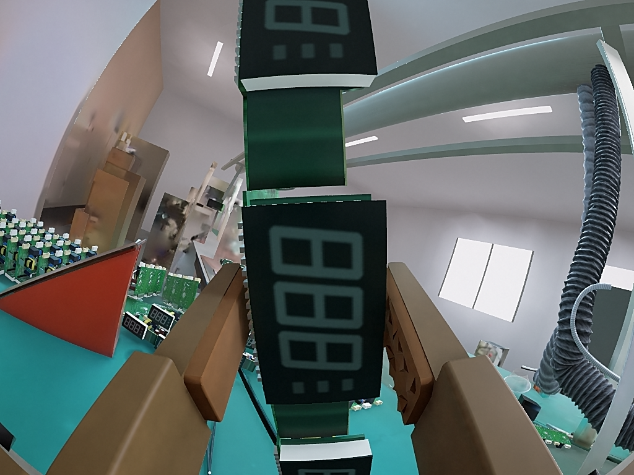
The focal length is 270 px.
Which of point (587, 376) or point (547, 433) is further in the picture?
point (547, 433)

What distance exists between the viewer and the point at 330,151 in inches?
2.16

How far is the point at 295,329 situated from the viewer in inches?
2.07

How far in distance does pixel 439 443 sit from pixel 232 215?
1.49 meters

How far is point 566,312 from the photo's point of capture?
0.35 m

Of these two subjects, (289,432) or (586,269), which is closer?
(289,432)

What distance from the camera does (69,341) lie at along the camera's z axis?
259mm

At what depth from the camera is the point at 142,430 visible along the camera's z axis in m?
0.02

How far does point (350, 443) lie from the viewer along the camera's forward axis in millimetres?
66

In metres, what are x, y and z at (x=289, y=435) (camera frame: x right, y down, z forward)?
(-0.008, 0.058, 0.066)

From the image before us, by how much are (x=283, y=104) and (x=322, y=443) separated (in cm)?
9.2

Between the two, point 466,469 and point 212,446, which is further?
point 212,446

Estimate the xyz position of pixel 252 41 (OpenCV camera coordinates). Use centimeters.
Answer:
(-1.3, -3.9, 4.4)

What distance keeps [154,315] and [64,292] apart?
16.9 centimetres

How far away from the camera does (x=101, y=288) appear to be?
0.28 meters

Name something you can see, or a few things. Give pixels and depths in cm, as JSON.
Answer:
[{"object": "fume extractor hose", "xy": [585, 379], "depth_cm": 27.2}, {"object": "green circuit board", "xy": [292, 250], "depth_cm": 5.0}, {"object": "grey hose", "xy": [588, 284], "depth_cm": 33.2}]

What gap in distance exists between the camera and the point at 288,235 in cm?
5.0

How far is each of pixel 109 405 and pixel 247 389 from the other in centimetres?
46.2
